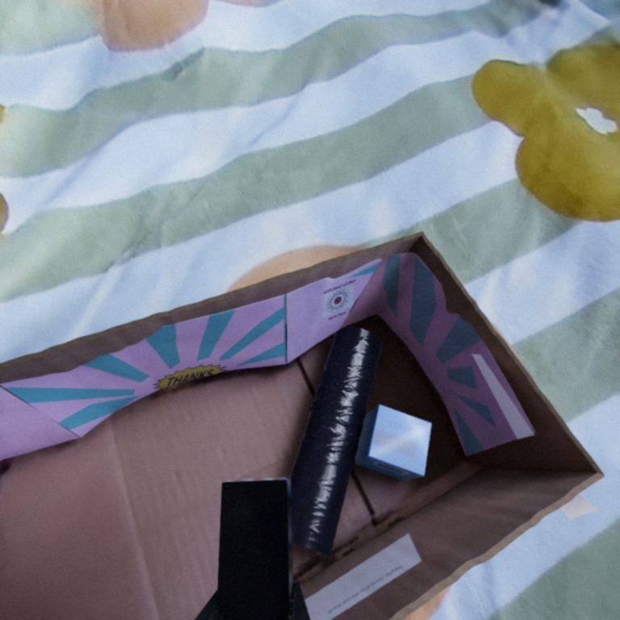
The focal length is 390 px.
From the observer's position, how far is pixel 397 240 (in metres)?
0.25

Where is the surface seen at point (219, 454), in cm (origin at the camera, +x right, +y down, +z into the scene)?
(-6.1, 9.8, 26.2)

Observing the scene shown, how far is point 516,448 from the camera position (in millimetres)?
246

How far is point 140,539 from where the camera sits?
0.765 feet

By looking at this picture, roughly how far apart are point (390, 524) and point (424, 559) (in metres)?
0.07

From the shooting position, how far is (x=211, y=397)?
0.28 meters

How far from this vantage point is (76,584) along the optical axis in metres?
0.22

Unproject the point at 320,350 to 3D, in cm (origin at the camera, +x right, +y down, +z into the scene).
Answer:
(0.9, 3.3, 30.9)

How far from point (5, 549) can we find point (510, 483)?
0.980 feet

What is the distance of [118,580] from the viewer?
22.3cm

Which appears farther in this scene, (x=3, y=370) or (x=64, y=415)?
(x=64, y=415)

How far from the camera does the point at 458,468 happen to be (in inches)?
11.13

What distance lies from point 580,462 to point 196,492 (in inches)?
8.86

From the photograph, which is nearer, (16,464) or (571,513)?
(571,513)

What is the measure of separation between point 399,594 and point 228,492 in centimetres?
11.0

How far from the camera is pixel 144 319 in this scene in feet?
0.67

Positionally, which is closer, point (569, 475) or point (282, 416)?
point (569, 475)
